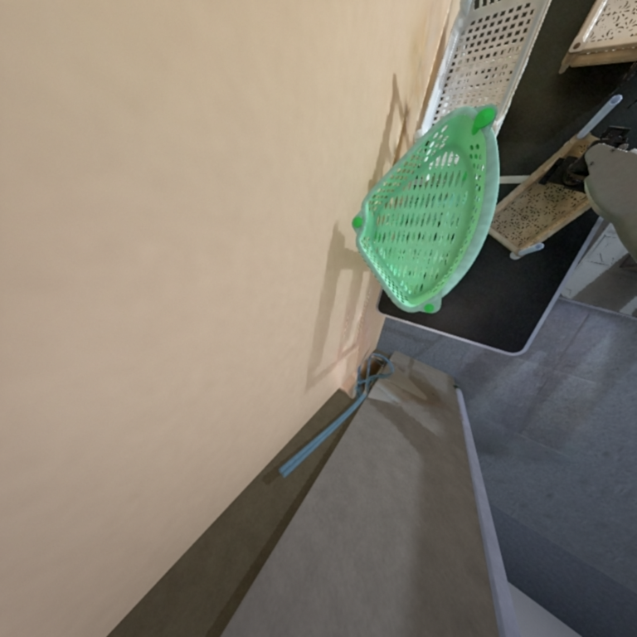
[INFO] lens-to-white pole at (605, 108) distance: 47.3 cm.
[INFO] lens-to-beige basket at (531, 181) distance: 64.5 cm.
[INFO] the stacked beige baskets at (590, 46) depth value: 51.4 cm.
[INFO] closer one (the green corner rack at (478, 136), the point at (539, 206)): The green corner rack at (478, 136).
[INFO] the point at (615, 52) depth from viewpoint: 52.0 cm.
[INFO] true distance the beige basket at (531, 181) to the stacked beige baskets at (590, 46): 30.2 cm.
